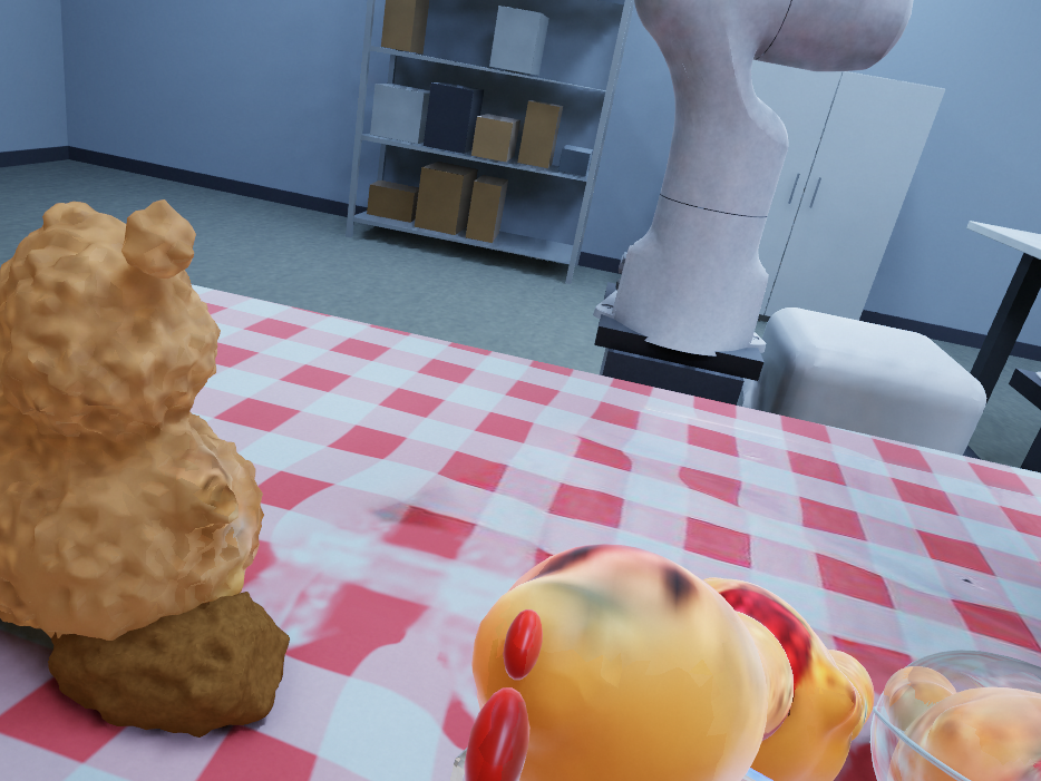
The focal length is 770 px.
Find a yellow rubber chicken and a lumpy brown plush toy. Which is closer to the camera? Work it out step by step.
Yellow rubber chicken: at (579, 637), depth ≈ 7.5 cm
Lumpy brown plush toy: at (94, 549), depth ≈ 26.6 cm
Depths: 7.5 < 26.6
Closer: yellow rubber chicken
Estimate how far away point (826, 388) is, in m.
0.827
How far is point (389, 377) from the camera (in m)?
0.632
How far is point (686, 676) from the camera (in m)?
0.079
